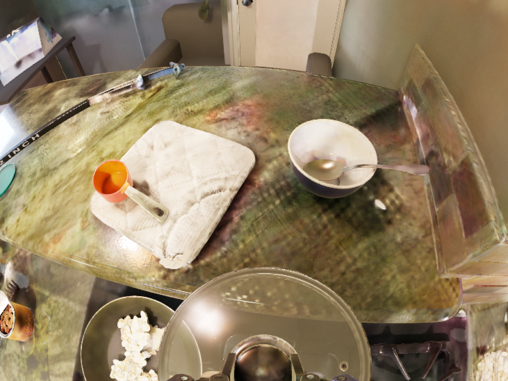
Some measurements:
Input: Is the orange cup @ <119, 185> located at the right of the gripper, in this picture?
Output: Nope
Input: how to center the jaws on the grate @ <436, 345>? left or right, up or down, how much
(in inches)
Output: Needs 12.2 inches right and 4.0 inches down to point at the grate @ <436, 345>.
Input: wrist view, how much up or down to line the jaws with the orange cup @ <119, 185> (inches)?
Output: Shift 6.8 inches up to line up.
